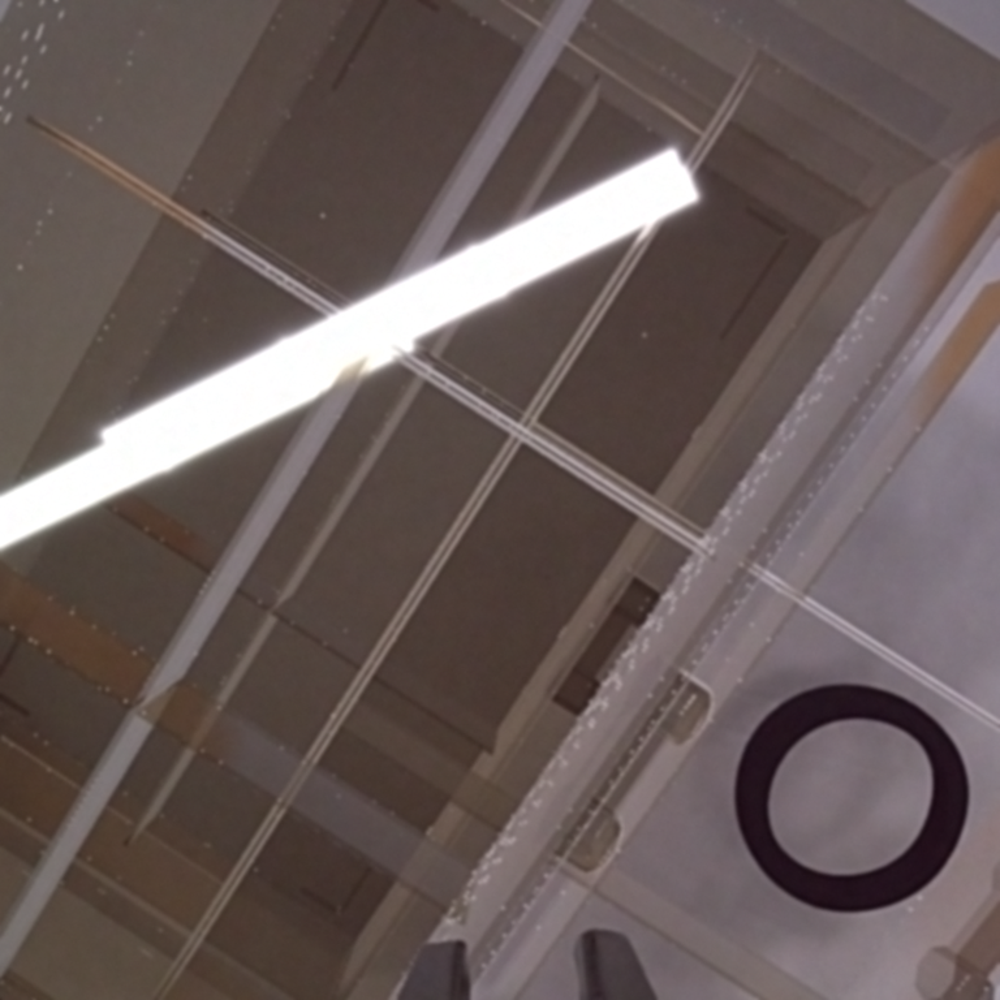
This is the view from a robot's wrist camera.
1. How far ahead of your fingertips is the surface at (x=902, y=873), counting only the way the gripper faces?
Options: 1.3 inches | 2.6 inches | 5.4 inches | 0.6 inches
2.6 inches
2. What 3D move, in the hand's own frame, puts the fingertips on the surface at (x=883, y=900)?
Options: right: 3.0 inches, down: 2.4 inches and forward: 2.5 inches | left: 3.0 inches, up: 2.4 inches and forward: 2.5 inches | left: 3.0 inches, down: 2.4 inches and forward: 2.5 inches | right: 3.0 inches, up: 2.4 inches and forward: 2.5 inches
right: 3.0 inches, down: 2.4 inches and forward: 2.5 inches
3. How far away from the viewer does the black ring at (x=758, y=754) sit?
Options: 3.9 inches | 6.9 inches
6.9 inches
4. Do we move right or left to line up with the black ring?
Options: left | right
right
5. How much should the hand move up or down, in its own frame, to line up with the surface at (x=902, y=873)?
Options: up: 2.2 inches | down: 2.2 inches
down: 2.2 inches
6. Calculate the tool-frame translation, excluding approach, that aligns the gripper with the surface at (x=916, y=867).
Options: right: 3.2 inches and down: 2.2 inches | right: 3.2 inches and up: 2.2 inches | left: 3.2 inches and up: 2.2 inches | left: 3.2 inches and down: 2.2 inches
right: 3.2 inches and down: 2.2 inches
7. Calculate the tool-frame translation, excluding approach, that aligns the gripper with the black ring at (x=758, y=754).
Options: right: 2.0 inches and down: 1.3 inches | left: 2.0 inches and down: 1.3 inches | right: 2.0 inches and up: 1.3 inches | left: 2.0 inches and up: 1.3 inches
right: 2.0 inches and down: 1.3 inches
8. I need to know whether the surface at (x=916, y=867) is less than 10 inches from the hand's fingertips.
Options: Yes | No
Yes
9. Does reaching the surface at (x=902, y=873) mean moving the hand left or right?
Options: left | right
right
